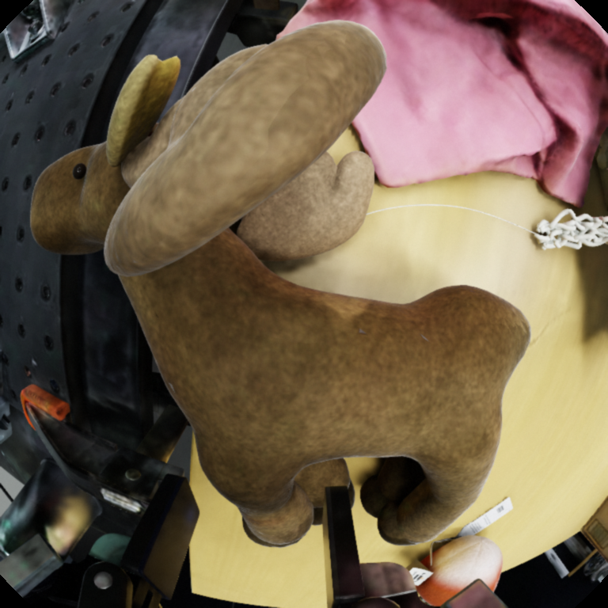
The point at <91, 287>: how far in front of the fingers, along the direction the hand points? Answer in inches.
1.8 in

left/right distance from the fingertips to the point at <91, 287>
Answer in inches.
left by 3.3 in

sideways + vertical offset from gripper axis to the point at <70, 315>
Answer in inches.
left by 3.8 in / up by 2.0 in

What three-part shift, in the hand's frame, reaches the point at <339, 190>? Answer in inches.
right by 1.1 in / up by 3.8 in / forward by 1.3 in

From the tips of the fingers, how far forward along the approach axis is the point at <70, 315>? Answer in inches.
1.5 in

